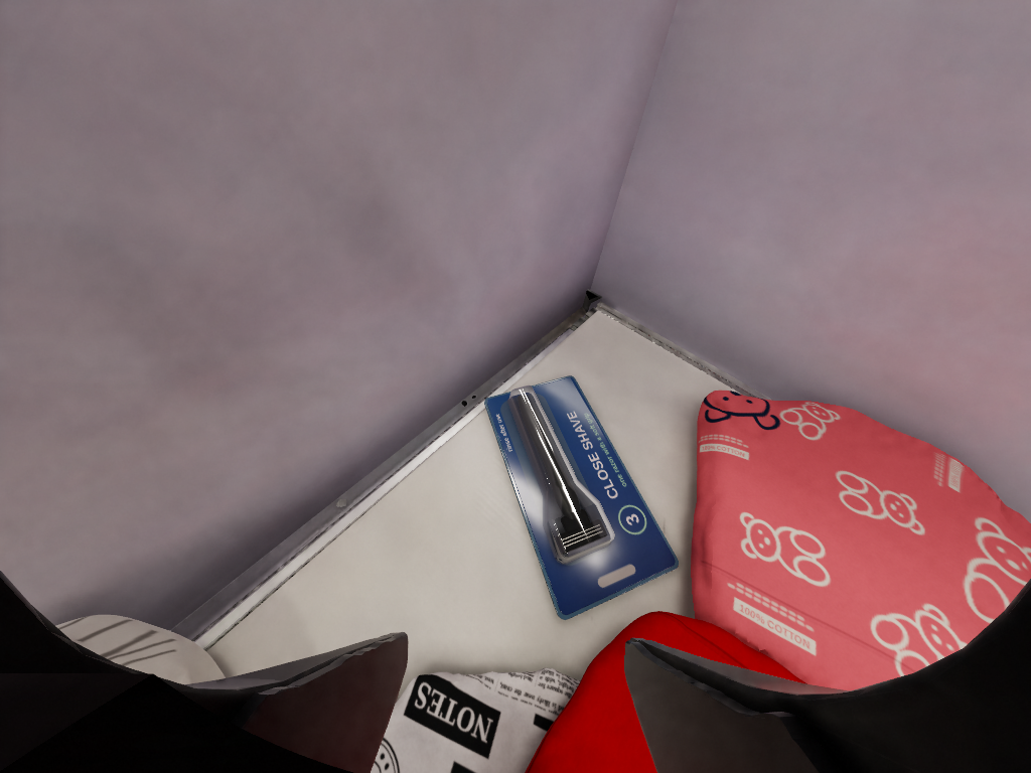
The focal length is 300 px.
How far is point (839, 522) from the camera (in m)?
0.228
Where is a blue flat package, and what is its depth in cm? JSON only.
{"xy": [547, 450], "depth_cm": 26.8}
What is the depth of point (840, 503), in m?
0.237
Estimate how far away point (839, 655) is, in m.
0.186
